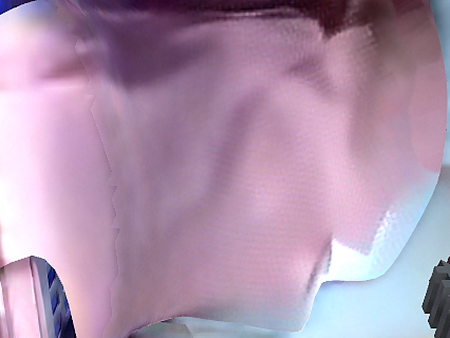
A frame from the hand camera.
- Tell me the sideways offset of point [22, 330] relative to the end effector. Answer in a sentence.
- To be in line with point [22, 330], the fingertips should slide 9 cm to the left.
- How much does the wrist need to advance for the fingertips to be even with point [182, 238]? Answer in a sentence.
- Along where the gripper points, the separation between its tips and point [182, 238] is 21 cm.
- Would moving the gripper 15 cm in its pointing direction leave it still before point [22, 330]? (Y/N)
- N.
